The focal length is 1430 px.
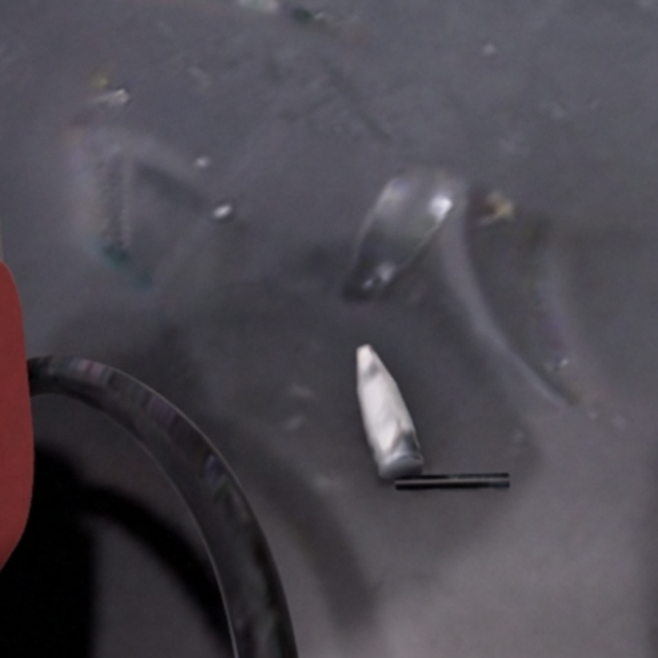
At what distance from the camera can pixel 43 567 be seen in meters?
0.213

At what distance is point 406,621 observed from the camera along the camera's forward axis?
0.206 metres

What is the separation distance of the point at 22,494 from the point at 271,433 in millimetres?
69

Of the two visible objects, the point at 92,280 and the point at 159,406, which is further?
the point at 92,280

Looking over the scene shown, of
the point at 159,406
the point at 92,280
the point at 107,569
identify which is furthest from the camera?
the point at 92,280

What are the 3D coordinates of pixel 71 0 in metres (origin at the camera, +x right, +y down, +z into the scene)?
(-0.047, -0.060, 0.260)

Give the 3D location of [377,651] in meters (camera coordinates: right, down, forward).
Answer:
(0.007, 0.045, 0.205)

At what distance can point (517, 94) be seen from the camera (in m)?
0.245

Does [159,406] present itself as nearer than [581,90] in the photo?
Yes

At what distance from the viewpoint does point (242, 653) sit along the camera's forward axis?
0.483 feet

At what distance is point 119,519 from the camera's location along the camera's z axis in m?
0.216

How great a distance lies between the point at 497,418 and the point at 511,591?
0.087 feet

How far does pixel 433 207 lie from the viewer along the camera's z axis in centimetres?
23.6

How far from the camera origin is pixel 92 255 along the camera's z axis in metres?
0.236

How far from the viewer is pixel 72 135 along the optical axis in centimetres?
24.7

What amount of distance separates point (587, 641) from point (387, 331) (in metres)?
0.056

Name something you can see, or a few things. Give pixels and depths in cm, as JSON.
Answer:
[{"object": "small white nozzle", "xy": [393, 427], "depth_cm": 21.1}]
